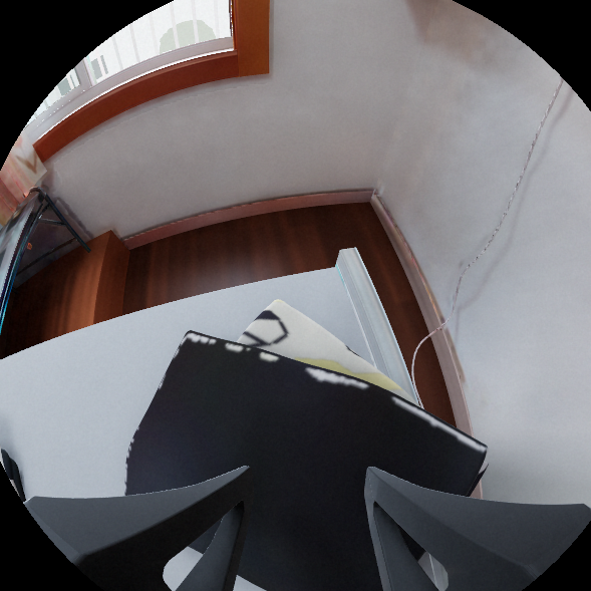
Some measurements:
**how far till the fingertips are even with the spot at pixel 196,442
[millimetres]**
31

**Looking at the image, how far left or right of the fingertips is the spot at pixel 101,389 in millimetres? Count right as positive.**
-192

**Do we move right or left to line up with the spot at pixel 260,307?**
left

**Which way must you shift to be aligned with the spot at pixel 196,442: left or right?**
left

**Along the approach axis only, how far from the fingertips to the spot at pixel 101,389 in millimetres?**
74

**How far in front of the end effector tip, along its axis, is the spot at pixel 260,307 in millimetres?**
112

